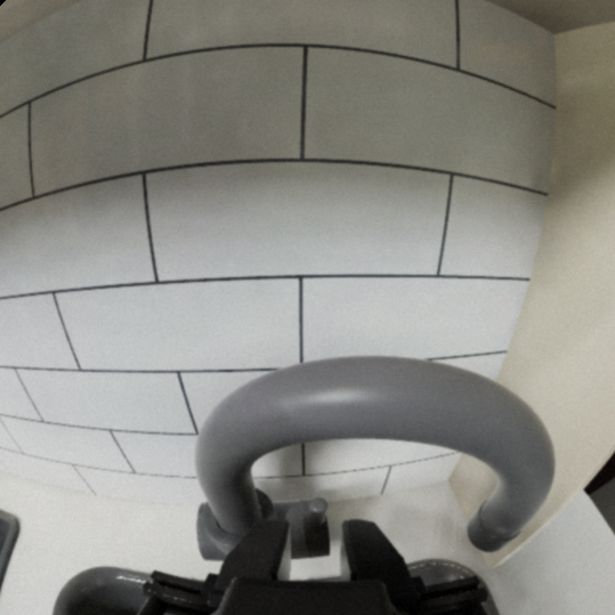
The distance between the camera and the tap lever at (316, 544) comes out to 11.3 centimeters.
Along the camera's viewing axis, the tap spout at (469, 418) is 5.6 centimeters out.
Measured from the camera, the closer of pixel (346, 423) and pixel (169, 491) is pixel (346, 423).
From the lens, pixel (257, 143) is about 8.2 centimeters away.
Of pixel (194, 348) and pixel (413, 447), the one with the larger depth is pixel (413, 447).
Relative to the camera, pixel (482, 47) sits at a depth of 6.7 centimeters.
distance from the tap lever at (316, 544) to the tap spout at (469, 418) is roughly 10.6 centimeters
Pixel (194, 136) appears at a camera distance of 7.9 centimeters.
